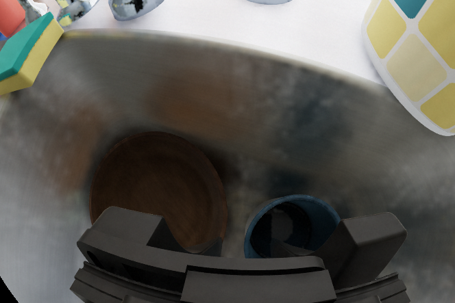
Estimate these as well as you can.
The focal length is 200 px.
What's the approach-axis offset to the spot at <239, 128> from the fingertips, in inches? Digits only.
1.9
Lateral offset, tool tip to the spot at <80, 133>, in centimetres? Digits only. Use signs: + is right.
-19.7
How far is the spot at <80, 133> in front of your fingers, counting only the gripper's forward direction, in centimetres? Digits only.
6.0
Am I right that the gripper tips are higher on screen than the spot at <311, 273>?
yes
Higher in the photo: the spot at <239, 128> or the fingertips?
the spot at <239, 128>
